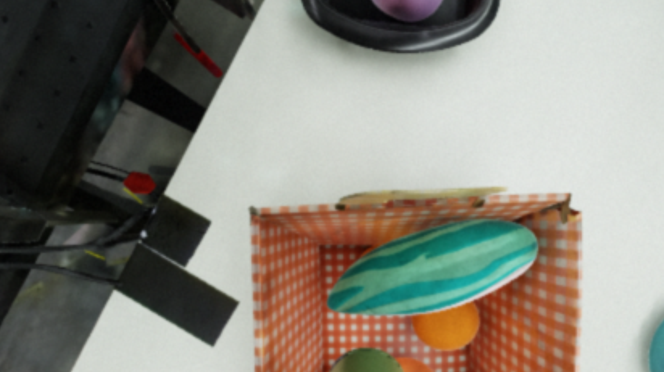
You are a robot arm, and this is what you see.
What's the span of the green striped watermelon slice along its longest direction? 12.6cm
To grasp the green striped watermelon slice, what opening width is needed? 4.6cm
